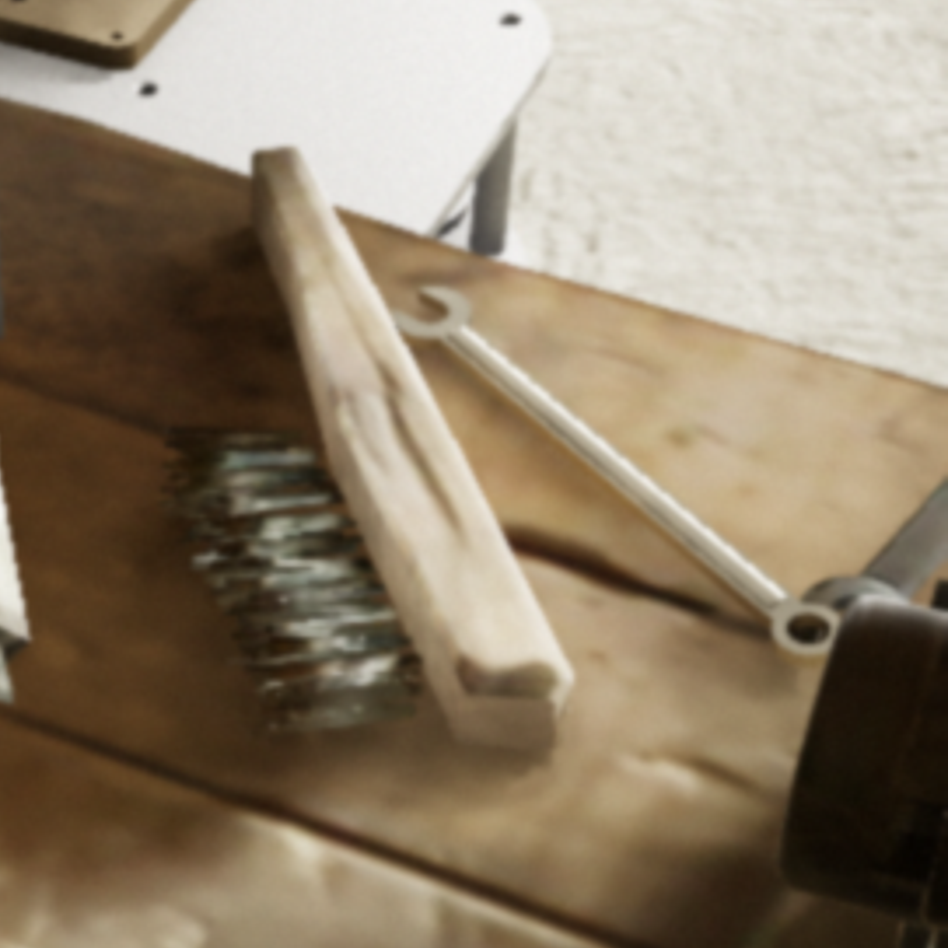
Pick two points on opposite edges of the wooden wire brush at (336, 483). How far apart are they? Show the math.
True size ≈ 6.9 cm
Edge pixels: (203, 550), (447, 428)
Apparent size = √((447 − 203)² + (550 − 428)²) = 273 px
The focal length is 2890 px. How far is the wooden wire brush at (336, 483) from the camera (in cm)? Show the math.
Depth = focal length × true size ÷ apparent size = 2890 × 6.9 ÷ 273 = 73.0 cm
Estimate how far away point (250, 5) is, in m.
1.49
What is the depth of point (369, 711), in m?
0.67
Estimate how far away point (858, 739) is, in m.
0.46
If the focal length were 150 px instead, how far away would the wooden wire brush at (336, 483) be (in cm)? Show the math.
Depth = focal length × true size ÷ apparent size = 150 × 6.9 ÷ 273 = 3.8 cm
